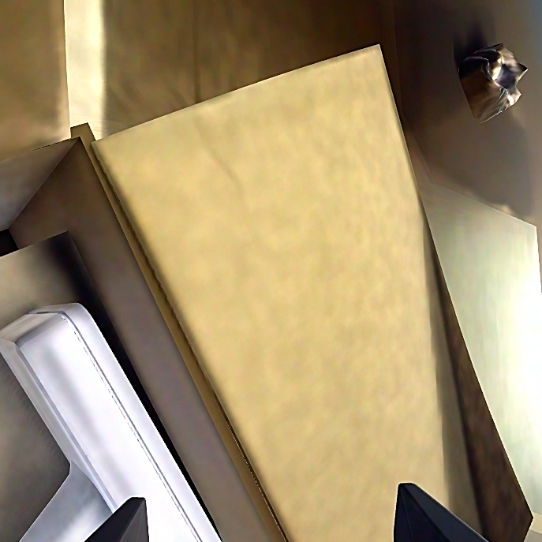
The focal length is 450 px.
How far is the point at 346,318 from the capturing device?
0.842ft

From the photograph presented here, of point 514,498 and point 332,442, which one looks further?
point 514,498

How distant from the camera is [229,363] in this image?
21.5cm

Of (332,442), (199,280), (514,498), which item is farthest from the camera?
(514,498)

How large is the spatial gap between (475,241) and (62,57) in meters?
1.243

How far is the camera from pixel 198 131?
0.668ft

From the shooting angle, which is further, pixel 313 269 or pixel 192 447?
pixel 192 447

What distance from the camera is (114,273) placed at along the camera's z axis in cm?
22.6

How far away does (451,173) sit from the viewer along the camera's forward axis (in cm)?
118.2

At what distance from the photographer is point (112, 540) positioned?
0.070 metres

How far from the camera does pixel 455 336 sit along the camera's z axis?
341 millimetres

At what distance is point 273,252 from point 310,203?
36 millimetres

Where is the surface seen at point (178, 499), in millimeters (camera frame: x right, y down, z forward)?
(-40, 99, 196)

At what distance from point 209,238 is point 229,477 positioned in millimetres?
126

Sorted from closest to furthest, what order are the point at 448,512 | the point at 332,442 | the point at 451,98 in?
the point at 448,512, the point at 332,442, the point at 451,98

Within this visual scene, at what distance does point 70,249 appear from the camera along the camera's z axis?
25.8 centimetres

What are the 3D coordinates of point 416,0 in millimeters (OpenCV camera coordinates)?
(372, -695, 1136)

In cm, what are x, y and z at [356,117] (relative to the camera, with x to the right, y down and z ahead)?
(5.1, -9.2, 26.8)

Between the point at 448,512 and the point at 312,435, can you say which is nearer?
the point at 448,512

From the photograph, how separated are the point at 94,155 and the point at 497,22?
159.8cm

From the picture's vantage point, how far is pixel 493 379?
1232 mm

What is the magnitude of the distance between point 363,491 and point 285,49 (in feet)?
2.703

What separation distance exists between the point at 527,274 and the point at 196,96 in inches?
45.27
